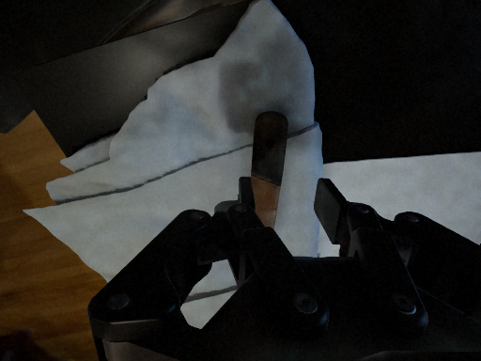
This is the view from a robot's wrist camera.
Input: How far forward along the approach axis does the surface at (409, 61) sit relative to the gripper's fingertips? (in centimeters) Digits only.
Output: 5.2
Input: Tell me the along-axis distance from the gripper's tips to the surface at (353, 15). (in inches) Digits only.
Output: 1.8
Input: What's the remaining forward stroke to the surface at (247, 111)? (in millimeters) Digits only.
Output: 43
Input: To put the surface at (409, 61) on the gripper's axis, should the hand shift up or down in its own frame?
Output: up
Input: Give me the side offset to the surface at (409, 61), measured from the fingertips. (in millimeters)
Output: 90 to the right
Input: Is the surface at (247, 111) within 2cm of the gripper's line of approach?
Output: Nope.
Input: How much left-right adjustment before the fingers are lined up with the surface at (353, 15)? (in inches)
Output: 1.8 to the right
